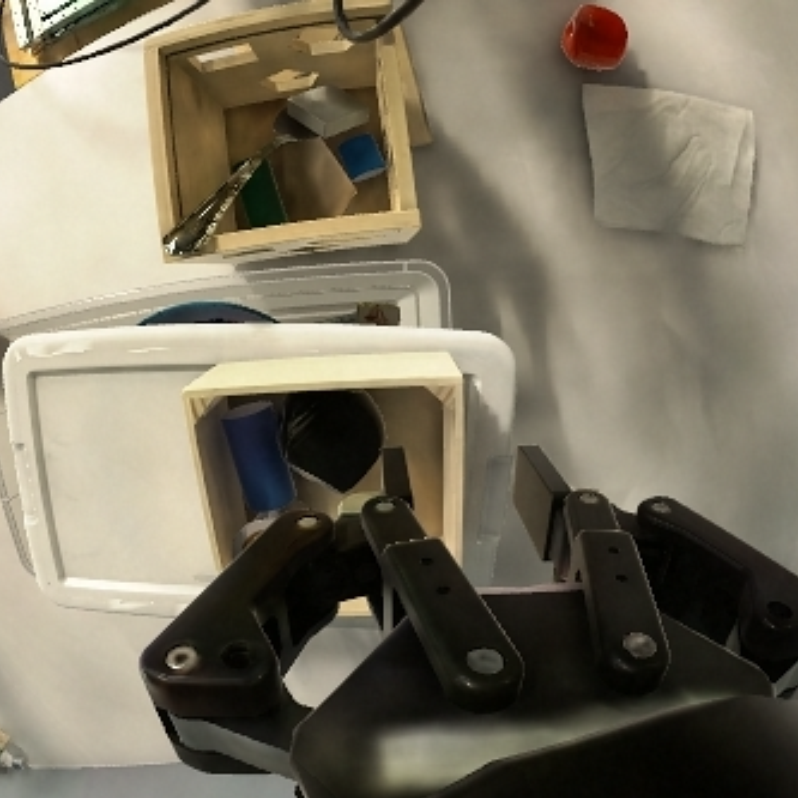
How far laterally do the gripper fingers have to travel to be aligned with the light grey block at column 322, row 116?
Left 6.0 centimetres.
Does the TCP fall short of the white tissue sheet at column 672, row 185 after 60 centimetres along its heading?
No.
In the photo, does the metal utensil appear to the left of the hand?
Yes.
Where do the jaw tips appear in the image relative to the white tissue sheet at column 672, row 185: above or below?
Below.
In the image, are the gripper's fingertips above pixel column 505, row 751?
Yes.
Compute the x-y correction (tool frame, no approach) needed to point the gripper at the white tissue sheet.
Right 23.1 centimetres, up 14.6 centimetres.
